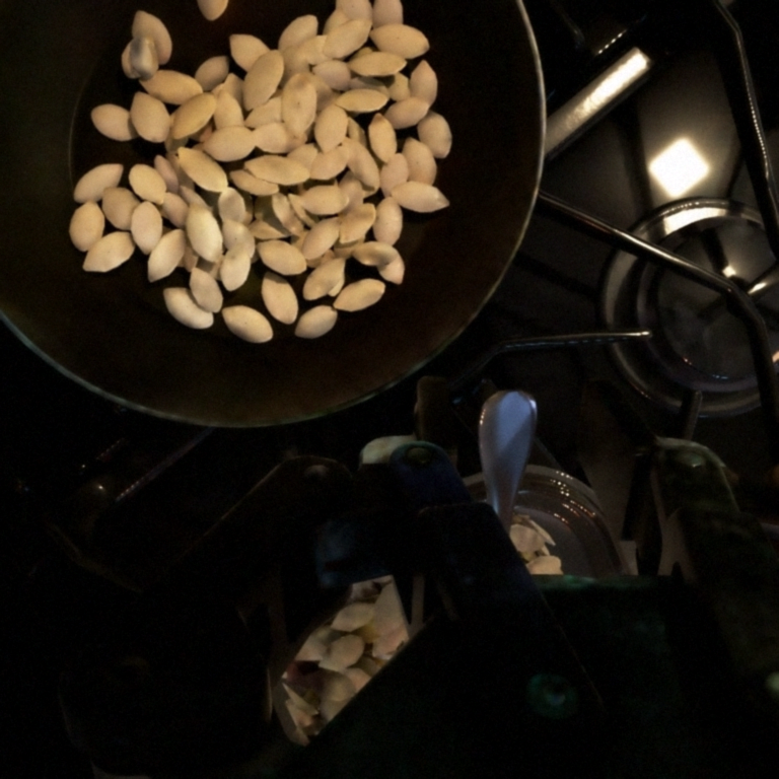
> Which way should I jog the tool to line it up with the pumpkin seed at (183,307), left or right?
Left
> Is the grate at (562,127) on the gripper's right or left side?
Right
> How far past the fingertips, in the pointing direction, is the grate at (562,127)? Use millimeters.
160 millimeters
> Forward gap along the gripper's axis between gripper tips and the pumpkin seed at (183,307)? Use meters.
0.090 meters
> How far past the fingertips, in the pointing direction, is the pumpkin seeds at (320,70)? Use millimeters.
118 millimeters
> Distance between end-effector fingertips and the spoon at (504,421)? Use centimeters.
0.7 centimeters
